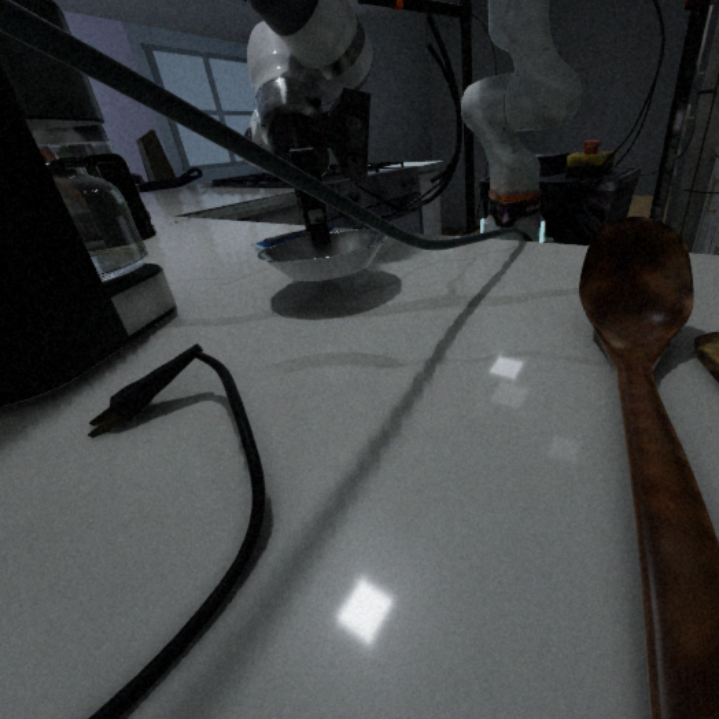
From where this photo was taken, how far away is the dark cable near (11, 22)?
Answer:
10.5 cm
What's the camera's distance to the metal bowl near (303, 264)?
Answer:
33.6 cm
how far away is the dark cable near (11, 22) from the metal bowl near (303, 264)
Answer:
23.6 cm
How far off is pixel (638, 449) from whoever took this picture?
Answer:
14.5 cm
Depth estimate for pixel (596, 310), please.
Answer:
23.9 cm
